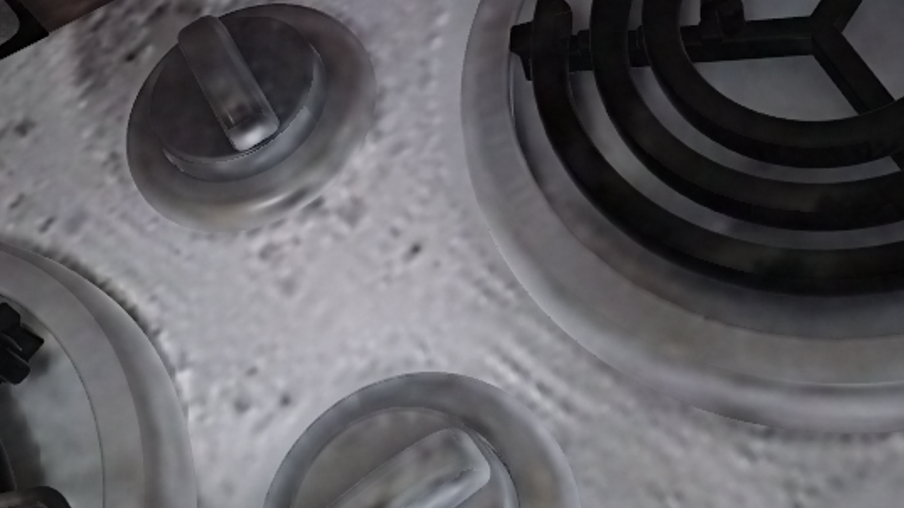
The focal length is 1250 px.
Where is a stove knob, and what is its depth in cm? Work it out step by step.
Pixel: (239, 71)
Edge pixels: (199, 178), (276, 18)
Apparent size = √((276 − 199)² + (178 − 18)²) = 178 px
True size ≈ 3.6 cm
Depth = focal length × true size / apparent size = 1250 × 3.6 / 178 = 25.3 cm
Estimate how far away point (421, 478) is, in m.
0.186
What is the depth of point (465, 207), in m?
0.234
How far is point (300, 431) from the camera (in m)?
0.219
